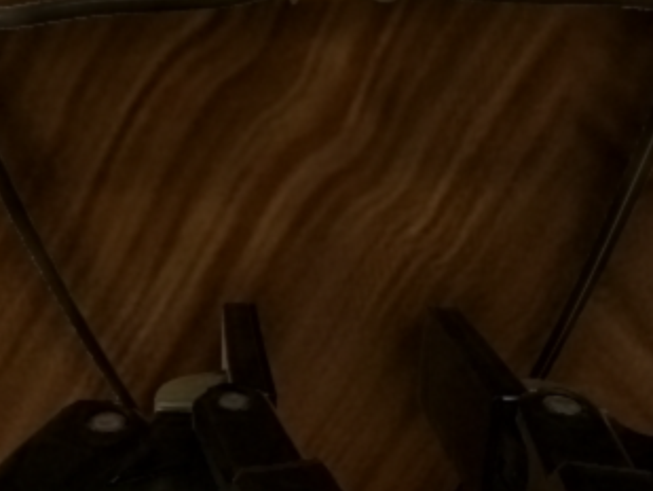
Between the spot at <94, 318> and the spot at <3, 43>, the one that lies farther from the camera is the spot at <94, 318>.
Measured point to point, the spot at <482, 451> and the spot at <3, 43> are 11.1 centimetres apart.
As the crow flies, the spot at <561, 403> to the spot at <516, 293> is 5.4 centimetres.
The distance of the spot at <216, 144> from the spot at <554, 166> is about 6.9 centimetres.
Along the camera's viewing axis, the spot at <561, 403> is 13.0 centimetres out.
